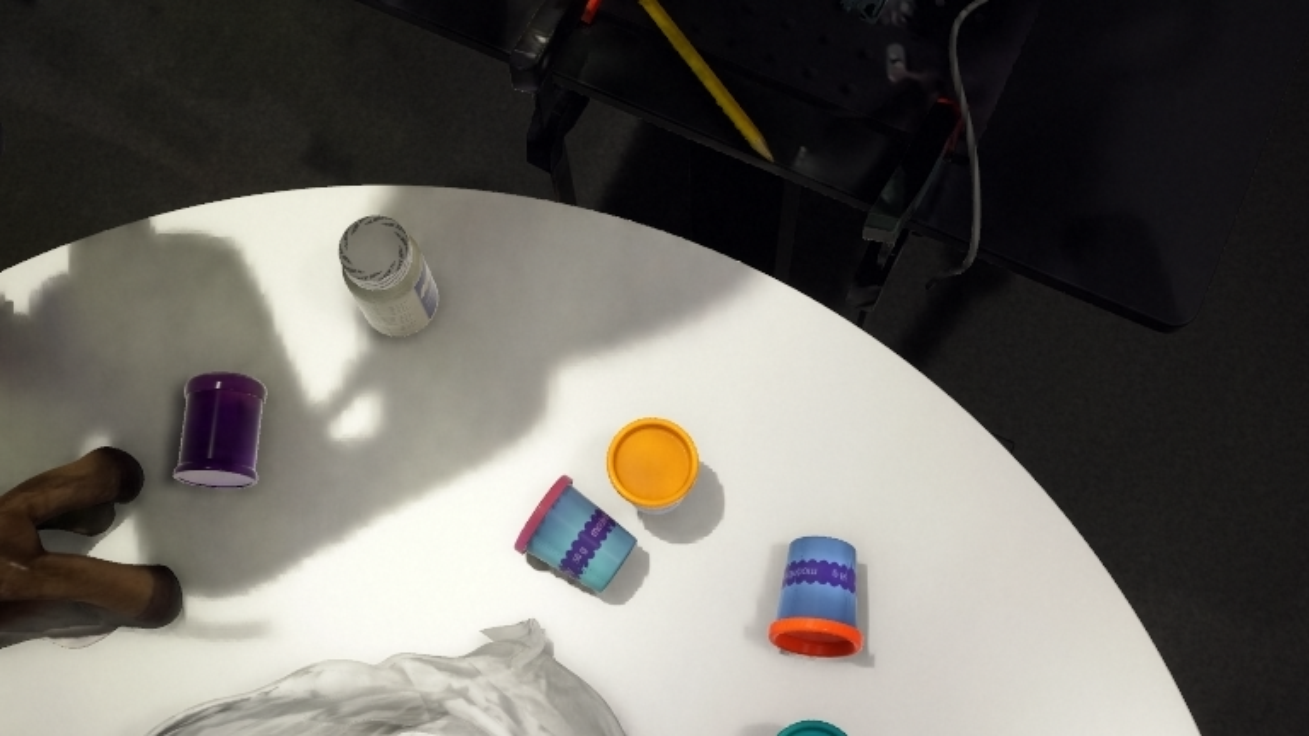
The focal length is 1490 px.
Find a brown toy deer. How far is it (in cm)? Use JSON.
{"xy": [63, 586], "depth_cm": 79.6}
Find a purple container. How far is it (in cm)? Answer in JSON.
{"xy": [234, 442], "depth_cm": 83.8}
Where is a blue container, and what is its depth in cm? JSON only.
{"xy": [592, 551], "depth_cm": 81.4}
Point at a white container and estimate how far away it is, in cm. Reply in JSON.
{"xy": [409, 314], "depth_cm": 86.9}
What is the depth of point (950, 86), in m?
0.895
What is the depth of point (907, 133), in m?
0.887
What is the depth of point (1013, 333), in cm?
164.4
